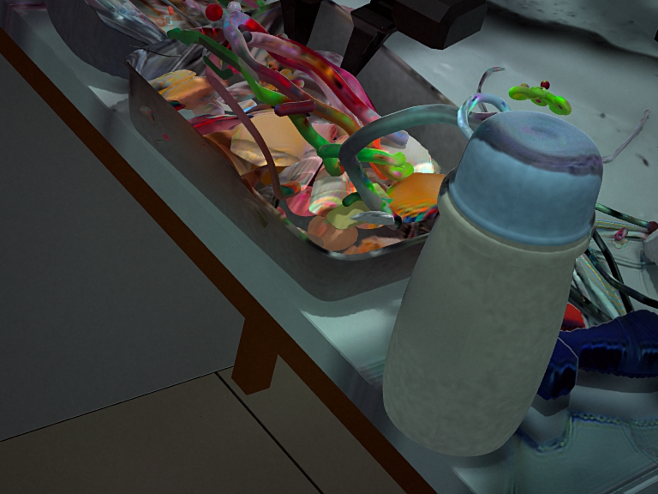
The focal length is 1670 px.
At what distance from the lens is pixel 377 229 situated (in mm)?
1038

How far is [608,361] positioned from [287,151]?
0.760 ft

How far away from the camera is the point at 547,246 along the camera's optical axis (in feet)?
2.649

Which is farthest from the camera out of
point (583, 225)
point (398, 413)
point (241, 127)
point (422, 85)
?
point (422, 85)

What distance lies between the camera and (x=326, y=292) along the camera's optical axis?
96.0 centimetres

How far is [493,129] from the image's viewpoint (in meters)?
0.808

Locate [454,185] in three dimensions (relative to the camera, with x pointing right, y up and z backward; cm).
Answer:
(6.2, 3.0, -82.2)

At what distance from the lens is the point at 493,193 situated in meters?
0.796

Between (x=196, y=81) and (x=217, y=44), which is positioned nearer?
(x=217, y=44)

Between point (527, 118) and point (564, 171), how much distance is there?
42mm

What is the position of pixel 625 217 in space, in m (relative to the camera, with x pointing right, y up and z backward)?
(0.194, 0.019, -1.094)

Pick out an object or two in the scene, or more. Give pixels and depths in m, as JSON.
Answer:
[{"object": "white bottle", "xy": [506, 337], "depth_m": 0.834}, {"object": "thin curved strand", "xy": [613, 154], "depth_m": 1.167}, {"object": "curved multicolored band", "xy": [371, 134], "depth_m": 0.908}, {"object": "long curved tube", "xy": [298, 55], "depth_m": 1.059}, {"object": "dark looped cord", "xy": [615, 280], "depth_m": 0.999}]

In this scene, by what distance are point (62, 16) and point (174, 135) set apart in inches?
5.56

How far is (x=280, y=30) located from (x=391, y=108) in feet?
0.326

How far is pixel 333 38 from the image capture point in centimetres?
117.1

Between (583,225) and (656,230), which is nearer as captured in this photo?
(583,225)

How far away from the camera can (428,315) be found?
0.845 meters

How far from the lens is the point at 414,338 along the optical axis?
33.74 inches
